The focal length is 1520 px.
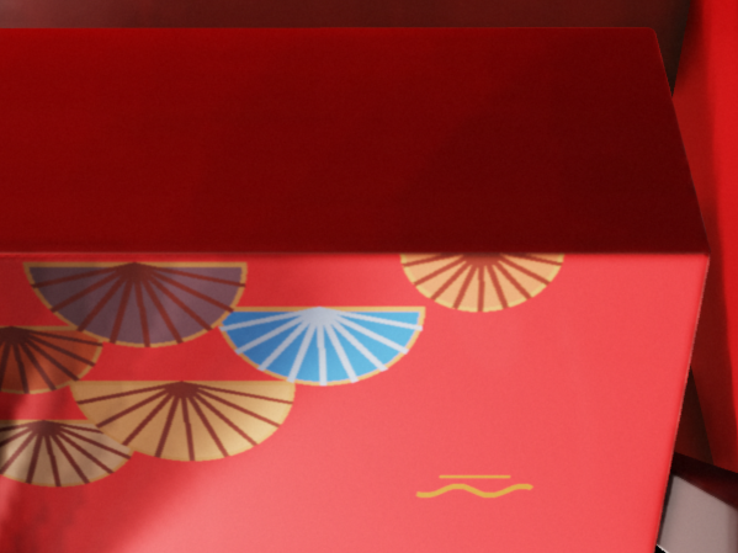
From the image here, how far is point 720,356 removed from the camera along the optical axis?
0.30 meters

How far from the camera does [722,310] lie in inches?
11.55

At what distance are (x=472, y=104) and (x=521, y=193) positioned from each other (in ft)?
0.05

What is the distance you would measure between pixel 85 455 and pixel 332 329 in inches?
1.29

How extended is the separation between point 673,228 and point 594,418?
0.94 inches

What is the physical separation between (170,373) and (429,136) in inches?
1.43

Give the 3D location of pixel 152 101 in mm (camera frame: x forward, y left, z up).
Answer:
(162, 23, 19)

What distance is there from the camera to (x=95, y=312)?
14.9 cm

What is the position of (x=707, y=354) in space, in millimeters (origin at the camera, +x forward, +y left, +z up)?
(307, -68, -16)

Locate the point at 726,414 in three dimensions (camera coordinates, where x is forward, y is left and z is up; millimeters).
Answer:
(291, -68, -26)

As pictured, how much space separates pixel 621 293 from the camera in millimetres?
147

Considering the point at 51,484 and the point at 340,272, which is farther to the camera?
the point at 51,484

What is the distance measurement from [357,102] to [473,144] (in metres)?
0.01

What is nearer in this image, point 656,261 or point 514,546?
point 656,261

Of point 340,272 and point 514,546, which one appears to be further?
point 514,546

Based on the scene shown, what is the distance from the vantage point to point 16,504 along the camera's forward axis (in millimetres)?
169

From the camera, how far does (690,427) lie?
12.20 inches

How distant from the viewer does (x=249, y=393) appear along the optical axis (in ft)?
0.51

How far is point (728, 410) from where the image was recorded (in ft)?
0.95

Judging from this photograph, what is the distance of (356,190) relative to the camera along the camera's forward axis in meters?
0.15

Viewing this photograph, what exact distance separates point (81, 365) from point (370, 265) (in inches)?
1.27
